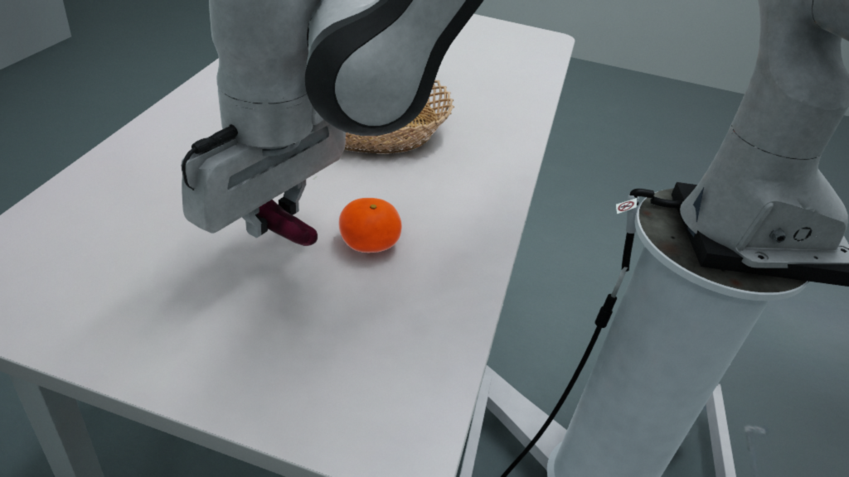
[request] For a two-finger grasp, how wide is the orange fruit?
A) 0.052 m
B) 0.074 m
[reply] B)
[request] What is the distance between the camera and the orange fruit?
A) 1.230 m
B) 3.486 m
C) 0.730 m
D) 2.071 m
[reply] C)
